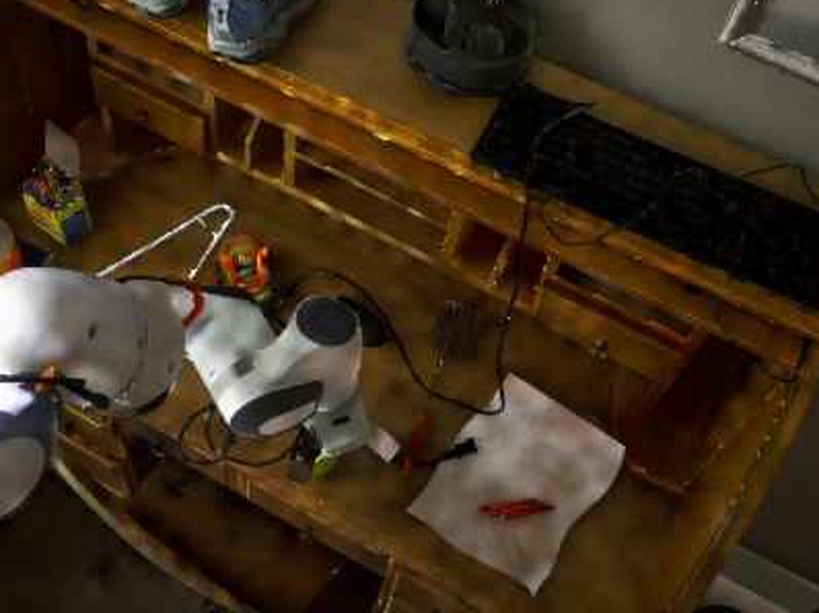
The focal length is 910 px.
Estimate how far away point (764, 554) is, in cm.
194.1
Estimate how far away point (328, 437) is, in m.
1.079
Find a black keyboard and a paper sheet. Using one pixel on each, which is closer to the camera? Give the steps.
Black keyboard: at (780, 233), depth ≈ 107.9 cm
Paper sheet: at (564, 445), depth ≈ 136.6 cm
Comparison: 107.9 < 136.6
Closer: black keyboard
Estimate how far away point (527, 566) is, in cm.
126.8
